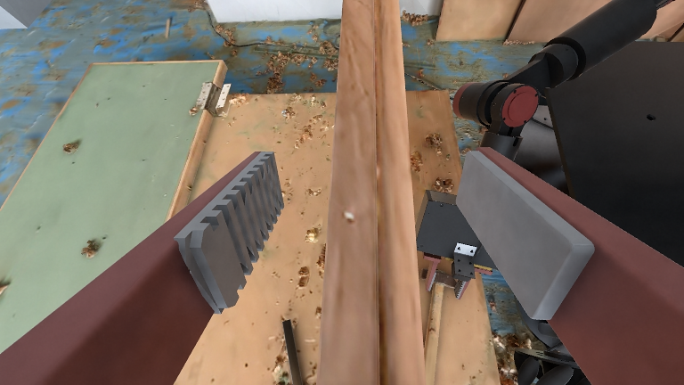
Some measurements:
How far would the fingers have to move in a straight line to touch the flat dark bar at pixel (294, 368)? About 17.6 in.
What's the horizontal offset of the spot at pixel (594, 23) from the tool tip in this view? About 10.9 in to the right.
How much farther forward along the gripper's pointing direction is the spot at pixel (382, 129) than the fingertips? It's 0.9 in.
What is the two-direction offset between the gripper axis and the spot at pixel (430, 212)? It needs 4.1 in to the right and 6.4 in down.
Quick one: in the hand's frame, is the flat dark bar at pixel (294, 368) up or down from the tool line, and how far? In the tool frame, the vertical correction needed to align with the flat dark bar at pixel (294, 368) is 16.4 in down.
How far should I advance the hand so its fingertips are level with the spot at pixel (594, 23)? Looks like 11.8 in.
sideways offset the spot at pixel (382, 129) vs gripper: Probably 0.2 in to the right.
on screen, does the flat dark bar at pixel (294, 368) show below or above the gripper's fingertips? The flat dark bar at pixel (294, 368) appears below the gripper's fingertips in the image.
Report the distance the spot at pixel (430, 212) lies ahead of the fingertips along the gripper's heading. That'd be 8.8 in.
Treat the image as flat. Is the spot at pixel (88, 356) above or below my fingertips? The spot at pixel (88, 356) appears below the fingertips in the image.
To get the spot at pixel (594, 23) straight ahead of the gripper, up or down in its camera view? Up, toward the spot at pixel (594, 23).
